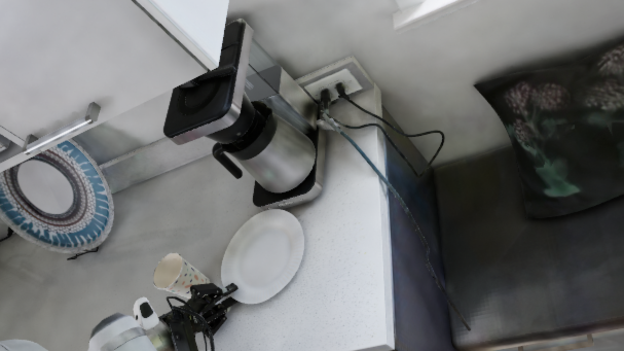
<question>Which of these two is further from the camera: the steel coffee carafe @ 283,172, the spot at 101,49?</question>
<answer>steel coffee carafe @ 283,172</answer>
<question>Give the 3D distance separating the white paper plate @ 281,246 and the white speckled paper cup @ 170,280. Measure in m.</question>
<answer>0.28</answer>
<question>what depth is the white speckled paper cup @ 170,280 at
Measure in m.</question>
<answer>1.43</answer>
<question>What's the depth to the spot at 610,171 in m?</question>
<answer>1.35</answer>
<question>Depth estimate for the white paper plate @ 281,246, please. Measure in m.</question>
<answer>1.38</answer>
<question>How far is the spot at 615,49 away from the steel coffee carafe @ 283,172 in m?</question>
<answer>0.77</answer>
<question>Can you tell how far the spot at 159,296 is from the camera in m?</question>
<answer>1.52</answer>
